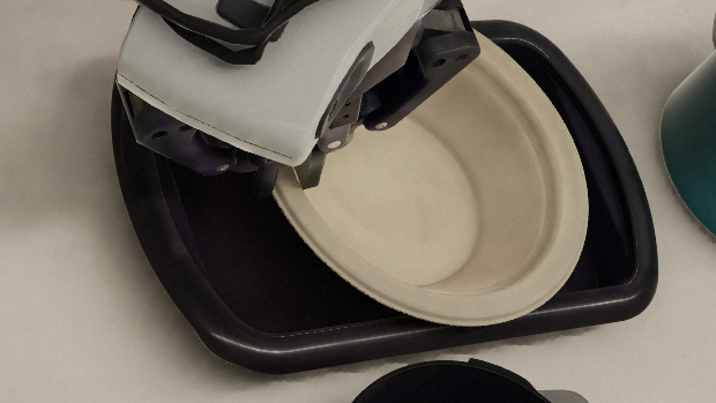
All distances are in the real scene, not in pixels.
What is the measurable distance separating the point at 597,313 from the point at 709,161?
0.381 feet

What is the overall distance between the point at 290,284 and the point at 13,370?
129 millimetres

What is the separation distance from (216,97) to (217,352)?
0.225 m

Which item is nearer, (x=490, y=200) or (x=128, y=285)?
(x=128, y=285)

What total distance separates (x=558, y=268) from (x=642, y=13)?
0.223 metres

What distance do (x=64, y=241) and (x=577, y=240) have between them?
217 mm

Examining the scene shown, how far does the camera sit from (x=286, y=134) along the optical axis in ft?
1.917

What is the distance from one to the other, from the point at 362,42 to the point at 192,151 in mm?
152

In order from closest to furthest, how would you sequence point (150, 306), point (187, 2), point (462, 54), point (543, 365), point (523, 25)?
point (187, 2) → point (462, 54) → point (150, 306) → point (543, 365) → point (523, 25)

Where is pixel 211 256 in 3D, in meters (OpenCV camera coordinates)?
(-0.059, 0.022, 0.817)

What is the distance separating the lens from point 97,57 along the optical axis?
843 mm

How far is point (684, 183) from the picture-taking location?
0.953 meters

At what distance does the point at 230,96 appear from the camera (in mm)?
585

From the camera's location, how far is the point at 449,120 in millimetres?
894

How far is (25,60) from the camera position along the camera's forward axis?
2.707 feet

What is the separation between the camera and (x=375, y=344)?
0.798 meters

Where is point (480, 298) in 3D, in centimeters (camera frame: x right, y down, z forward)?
(4.9, 3.9, 81.4)

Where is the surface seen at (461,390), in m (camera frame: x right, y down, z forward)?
(0.039, 0.071, 0.757)

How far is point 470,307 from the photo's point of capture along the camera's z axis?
808 millimetres

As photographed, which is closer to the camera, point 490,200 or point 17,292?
point 17,292

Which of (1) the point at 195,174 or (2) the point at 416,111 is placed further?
(2) the point at 416,111

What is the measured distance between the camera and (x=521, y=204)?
876 mm

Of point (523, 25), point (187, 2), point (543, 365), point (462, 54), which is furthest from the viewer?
point (523, 25)
